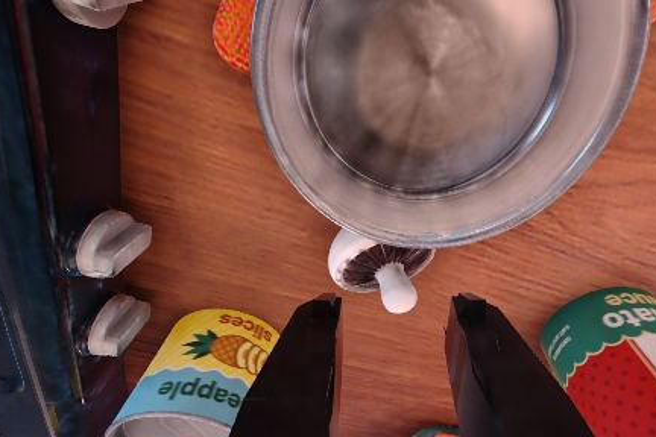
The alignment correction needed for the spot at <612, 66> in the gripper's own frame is 2.2 inches to the right and 2.6 inches up.
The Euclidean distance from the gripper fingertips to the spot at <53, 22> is 4.7 inches.
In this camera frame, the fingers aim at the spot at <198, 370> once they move down.
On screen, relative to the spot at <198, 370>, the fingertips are higher.
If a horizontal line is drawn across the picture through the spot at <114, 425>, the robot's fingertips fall above it.
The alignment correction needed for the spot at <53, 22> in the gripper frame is 3.4 inches to the left and 3.0 inches up.
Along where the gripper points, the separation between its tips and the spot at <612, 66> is 0.9 inches.
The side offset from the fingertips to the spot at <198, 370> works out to 3.3 inches to the left.
